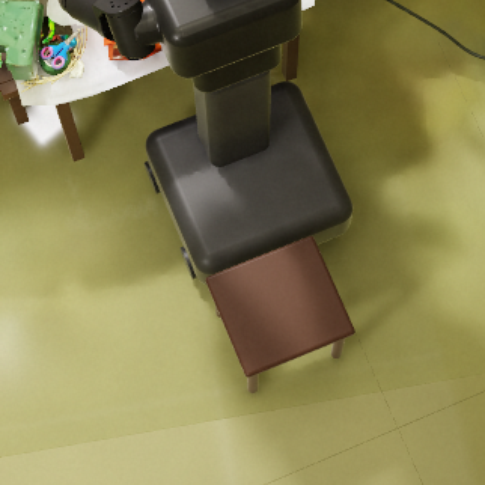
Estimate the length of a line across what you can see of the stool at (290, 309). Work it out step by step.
True span ≈ 31.9 cm
Edge pixels: (228, 335), (337, 290)
Apparent span = √((337 - 228)² + (335 - 290)²) = 118 px
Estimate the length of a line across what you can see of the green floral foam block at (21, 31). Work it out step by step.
True span ≈ 20.5 cm
Edge pixels: (21, 0), (21, 79)
Apparent span = 79 - 0 = 79 px
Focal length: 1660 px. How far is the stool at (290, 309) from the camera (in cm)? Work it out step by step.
Depth = focal length × true span / apparent span = 1660 × 31.9 / 118 = 448.8 cm
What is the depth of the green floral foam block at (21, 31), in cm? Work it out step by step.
Depth = focal length × true span / apparent span = 1660 × 20.5 / 79 = 430.8 cm
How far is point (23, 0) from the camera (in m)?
4.316
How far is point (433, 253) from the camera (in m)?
4.907
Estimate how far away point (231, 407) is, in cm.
472.7
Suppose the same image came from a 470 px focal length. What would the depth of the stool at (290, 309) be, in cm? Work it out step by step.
Depth = focal length × true span / apparent span = 470 × 31.9 / 118 = 127.1 cm
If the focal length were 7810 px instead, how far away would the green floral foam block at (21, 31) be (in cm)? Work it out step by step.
Depth = focal length × true span / apparent span = 7810 × 20.5 / 79 = 2026.6 cm
